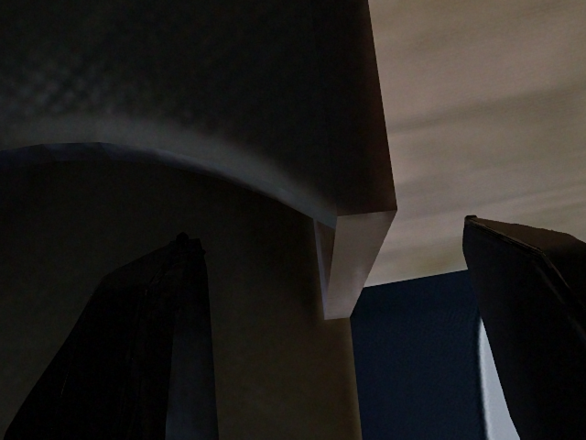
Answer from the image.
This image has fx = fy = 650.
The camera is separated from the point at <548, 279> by 0.07 m.
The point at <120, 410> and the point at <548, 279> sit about 0.05 m from each other.
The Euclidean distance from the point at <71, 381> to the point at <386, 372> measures 1.22 m.
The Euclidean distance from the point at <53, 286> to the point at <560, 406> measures 0.09 m.
